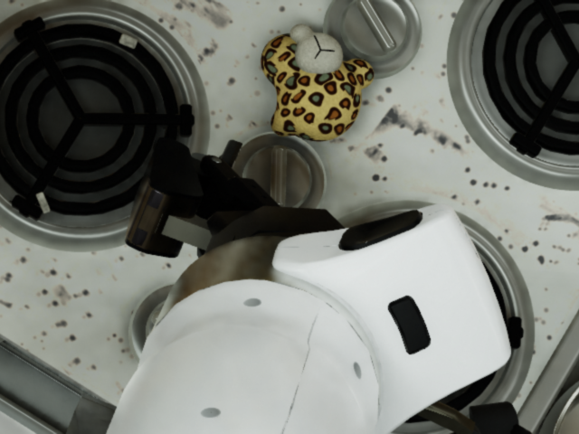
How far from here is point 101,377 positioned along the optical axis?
1063mm

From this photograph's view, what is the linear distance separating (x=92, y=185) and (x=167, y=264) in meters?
0.057

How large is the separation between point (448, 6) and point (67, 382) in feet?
0.984

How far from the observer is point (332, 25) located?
1.099 m

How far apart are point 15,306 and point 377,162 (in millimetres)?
203

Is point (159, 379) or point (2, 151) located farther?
point (2, 151)

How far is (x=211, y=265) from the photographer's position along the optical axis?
2.501 feet

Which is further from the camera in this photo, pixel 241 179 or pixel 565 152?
pixel 565 152

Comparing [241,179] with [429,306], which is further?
[241,179]

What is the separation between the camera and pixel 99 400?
2.704 feet

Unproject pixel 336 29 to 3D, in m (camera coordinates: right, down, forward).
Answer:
(0.025, -0.099, 1.099)

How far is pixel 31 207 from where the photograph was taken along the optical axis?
1.054 m

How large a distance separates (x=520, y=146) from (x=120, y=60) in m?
0.213

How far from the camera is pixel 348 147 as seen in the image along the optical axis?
1.096 meters

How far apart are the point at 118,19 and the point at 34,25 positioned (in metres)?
0.044

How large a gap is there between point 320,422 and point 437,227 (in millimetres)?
113

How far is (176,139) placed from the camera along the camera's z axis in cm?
108.2

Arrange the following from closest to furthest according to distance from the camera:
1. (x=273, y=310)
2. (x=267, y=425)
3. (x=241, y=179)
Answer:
(x=267, y=425) < (x=273, y=310) < (x=241, y=179)

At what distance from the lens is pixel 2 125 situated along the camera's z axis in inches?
42.23

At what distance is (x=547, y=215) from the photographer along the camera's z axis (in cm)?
110.2

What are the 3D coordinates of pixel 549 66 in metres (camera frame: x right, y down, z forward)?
(0.139, -0.080, 1.111)

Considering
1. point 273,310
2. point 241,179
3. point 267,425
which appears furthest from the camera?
point 241,179

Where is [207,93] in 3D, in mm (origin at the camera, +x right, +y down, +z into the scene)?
(-43, -65, 1092)
